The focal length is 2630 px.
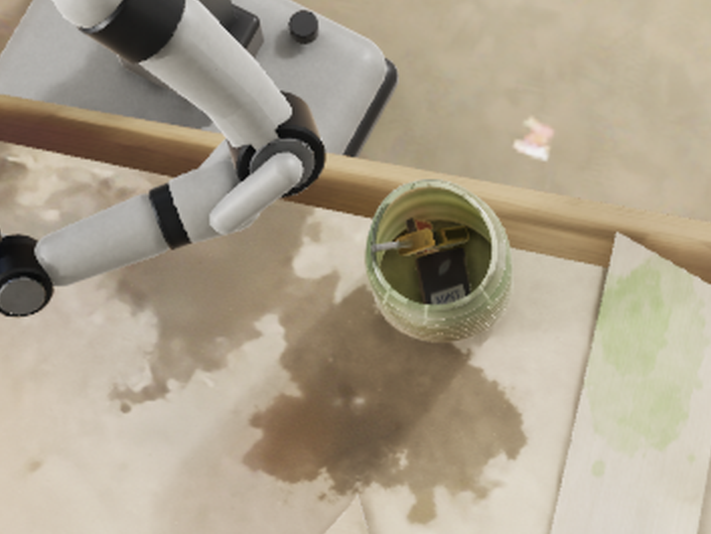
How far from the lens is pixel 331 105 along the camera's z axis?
3526 millimetres

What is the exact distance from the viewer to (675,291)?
285.2cm

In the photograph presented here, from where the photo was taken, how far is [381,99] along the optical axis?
3.62 meters

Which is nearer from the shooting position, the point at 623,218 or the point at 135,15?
the point at 135,15

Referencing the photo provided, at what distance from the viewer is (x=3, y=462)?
2.86m

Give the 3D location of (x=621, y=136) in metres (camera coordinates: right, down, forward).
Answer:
(0.376, -0.185, 3.710)

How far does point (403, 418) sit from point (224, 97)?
536 millimetres

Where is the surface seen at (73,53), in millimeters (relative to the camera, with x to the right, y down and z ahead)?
(-379, -287, 3558)

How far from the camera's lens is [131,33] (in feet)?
7.79

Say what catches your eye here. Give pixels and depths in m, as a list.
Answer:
- green ribbed container (411, 202): 2.786 m

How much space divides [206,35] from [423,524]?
66.7cm

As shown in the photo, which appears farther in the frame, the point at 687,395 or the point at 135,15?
the point at 687,395

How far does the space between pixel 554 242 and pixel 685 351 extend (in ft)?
0.65

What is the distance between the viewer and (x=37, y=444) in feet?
9.38

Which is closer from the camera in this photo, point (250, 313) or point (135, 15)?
point (135, 15)

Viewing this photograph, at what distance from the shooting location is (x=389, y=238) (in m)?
2.85

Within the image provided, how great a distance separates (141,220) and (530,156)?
125.6 centimetres

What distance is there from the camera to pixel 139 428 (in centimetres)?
285.8
